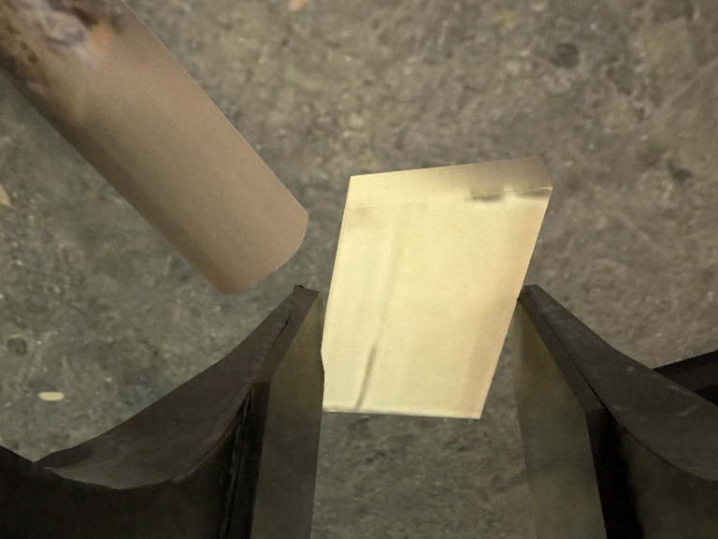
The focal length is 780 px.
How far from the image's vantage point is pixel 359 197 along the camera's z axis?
0.132 m

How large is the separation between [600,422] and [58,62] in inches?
6.80

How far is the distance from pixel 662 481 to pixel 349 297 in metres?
0.076

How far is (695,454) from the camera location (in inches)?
2.80

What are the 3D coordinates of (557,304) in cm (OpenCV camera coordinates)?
(3.3, 0.6, 12.9)

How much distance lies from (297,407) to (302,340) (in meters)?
0.010

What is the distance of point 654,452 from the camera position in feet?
0.238

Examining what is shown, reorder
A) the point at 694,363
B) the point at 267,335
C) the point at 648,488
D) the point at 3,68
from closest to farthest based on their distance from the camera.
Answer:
the point at 648,488 → the point at 267,335 → the point at 3,68 → the point at 694,363

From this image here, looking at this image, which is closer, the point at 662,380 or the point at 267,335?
the point at 662,380

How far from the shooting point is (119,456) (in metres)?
0.077

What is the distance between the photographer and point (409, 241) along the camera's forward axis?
0.436 ft

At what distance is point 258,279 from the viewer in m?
0.239

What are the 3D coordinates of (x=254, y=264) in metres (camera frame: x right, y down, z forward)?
(-0.032, -0.002, 0.237)

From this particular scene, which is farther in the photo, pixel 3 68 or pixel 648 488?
pixel 3 68

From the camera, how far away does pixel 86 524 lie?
49mm

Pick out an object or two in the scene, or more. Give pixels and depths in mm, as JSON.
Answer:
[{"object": "wooden stick", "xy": [122, 91], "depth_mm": 210}, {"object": "offcut", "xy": [421, 256], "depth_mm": 135}]

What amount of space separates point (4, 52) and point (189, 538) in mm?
175

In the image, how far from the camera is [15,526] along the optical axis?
0.132 feet
